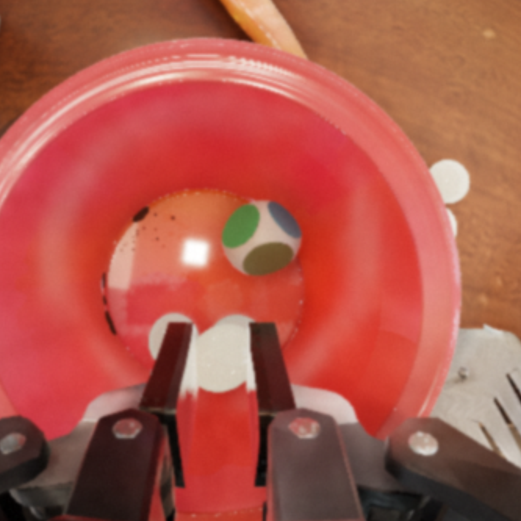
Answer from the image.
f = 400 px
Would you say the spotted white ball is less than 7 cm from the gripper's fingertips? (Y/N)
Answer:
Y.
